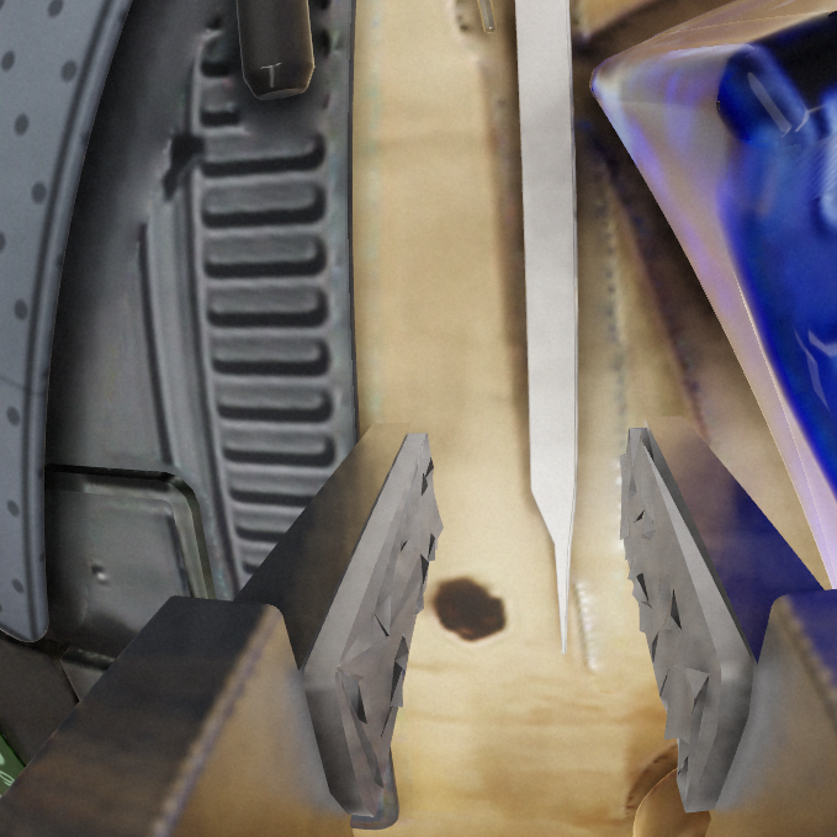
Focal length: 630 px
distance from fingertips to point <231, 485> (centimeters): 4.4
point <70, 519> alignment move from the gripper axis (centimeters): left 7.7; down 1.6
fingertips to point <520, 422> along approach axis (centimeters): 1.5
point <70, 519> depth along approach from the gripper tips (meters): 0.011
